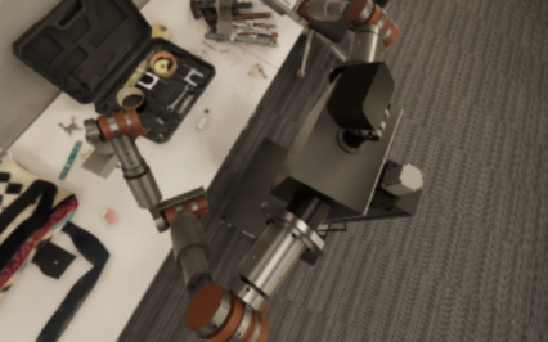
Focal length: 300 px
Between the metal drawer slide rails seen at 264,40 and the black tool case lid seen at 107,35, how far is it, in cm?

About 57.6 cm.

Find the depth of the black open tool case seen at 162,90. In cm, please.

About 118.8 cm.

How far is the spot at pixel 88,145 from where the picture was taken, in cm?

About 112.7 cm.

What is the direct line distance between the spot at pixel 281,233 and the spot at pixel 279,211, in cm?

About 5.0 cm.

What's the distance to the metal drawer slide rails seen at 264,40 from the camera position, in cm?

About 129.9 cm.

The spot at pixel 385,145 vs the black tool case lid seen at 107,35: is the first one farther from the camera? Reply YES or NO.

NO.

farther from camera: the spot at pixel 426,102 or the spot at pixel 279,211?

The spot at pixel 426,102.

